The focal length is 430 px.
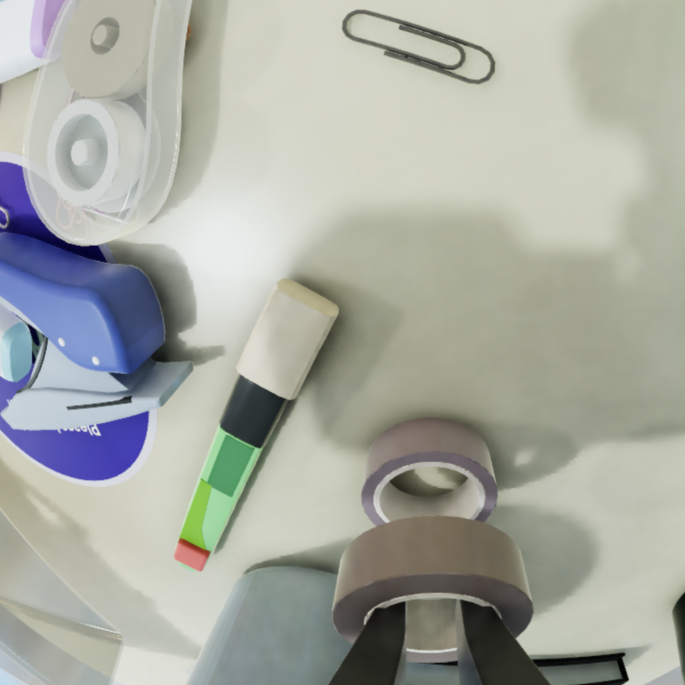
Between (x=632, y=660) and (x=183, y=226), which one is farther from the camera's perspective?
(x=632, y=660)

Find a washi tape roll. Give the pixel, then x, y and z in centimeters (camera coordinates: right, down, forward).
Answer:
(450, 449), at (2.6, 2.7, 10.2)

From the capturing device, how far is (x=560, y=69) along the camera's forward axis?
0.072 m

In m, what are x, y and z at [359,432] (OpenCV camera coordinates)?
(0.004, 0.025, 0.121)

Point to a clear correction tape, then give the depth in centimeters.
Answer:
(129, 151), 7.7 centimeters

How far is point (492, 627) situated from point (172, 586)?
0.178 m

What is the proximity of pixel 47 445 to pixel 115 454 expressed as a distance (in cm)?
4.3

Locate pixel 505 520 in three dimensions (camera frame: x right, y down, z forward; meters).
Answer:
(0.052, 0.061, 0.130)

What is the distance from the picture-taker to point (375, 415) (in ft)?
0.385

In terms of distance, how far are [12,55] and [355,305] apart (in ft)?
0.382

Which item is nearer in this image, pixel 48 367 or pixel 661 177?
pixel 661 177

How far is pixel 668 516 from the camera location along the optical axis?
0.405 ft

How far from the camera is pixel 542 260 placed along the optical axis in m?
0.092

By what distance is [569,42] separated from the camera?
0.069 m

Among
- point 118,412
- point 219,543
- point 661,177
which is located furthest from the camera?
point 219,543

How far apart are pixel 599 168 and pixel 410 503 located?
4.20 inches

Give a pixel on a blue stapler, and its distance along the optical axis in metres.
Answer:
[120,327], 0.094 metres

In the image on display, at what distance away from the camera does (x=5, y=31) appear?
0.069 metres

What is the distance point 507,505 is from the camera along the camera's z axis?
12.7cm

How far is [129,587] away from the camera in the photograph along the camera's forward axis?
0.640ft
